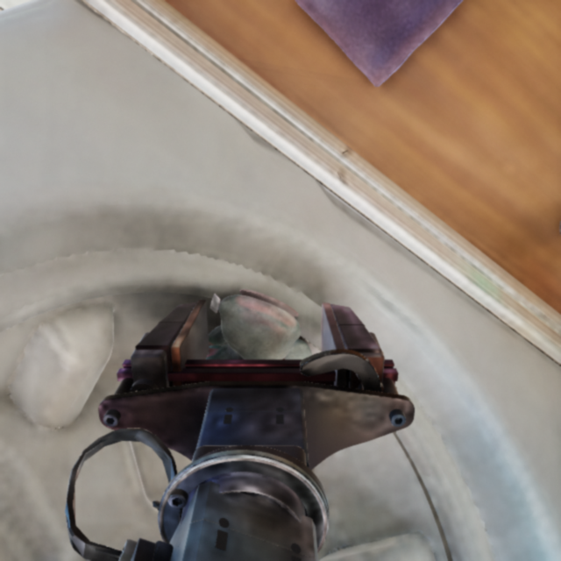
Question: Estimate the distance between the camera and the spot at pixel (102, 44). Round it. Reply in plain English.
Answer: Relative to the camera, the spot at pixel (102, 44) sits at a depth of 21 cm.

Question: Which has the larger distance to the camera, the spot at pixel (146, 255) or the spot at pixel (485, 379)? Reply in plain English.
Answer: Of the pair the spot at pixel (146, 255) and the spot at pixel (485, 379), the one farther out is the spot at pixel (485, 379).

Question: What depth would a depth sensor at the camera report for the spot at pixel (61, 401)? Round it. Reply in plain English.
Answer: From the viewpoint of this photo, the spot at pixel (61, 401) is 20 cm away.

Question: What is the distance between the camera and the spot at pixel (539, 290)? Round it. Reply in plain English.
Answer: In camera coordinates, the spot at pixel (539, 290) has a depth of 30 cm.

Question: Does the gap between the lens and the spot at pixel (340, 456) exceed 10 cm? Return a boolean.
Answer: True

